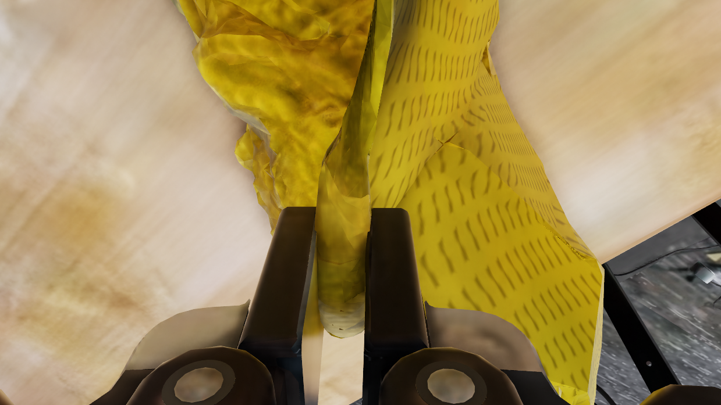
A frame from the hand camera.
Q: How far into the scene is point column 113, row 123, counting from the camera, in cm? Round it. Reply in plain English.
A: The range from the camera to point column 113, row 123 is 17 centimeters.
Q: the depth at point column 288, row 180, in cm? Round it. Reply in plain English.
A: Measured from the camera, point column 288, row 180 is 16 centimeters away.
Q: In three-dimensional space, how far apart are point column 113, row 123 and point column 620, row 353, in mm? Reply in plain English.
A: Point column 620, row 353 lies at a distance from point column 113, row 123 of about 1901 millimeters.
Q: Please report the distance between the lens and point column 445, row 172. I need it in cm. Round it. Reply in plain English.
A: The camera is separated from point column 445, row 172 by 11 centimeters.
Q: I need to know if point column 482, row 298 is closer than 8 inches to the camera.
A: yes
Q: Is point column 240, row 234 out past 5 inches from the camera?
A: yes
